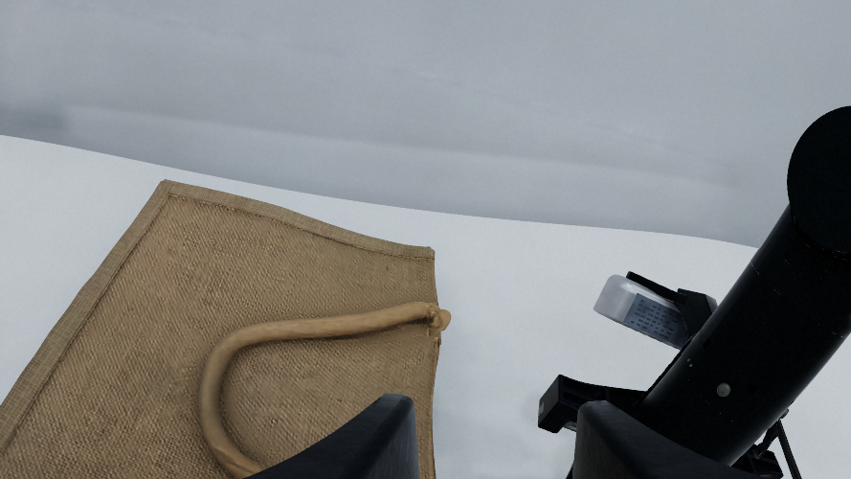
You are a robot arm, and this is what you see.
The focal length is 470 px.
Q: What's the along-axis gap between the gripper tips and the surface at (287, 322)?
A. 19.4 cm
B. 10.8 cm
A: A. 19.4 cm
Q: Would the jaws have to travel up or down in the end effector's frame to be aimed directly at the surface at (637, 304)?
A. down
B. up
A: A. down
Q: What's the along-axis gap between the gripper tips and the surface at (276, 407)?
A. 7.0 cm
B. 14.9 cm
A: B. 14.9 cm
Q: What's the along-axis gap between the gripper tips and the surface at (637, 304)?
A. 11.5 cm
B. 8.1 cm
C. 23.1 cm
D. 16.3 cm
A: D. 16.3 cm
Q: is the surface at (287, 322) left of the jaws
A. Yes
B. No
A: A. Yes
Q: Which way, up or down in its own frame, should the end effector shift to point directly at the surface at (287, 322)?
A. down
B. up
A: A. down
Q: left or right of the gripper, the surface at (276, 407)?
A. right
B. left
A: B. left
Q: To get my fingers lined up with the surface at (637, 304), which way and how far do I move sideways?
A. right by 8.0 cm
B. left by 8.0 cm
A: A. right by 8.0 cm
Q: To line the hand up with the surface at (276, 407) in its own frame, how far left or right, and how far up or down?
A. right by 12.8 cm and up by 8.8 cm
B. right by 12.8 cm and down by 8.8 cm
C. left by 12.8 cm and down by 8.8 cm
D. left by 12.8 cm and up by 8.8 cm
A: C. left by 12.8 cm and down by 8.8 cm
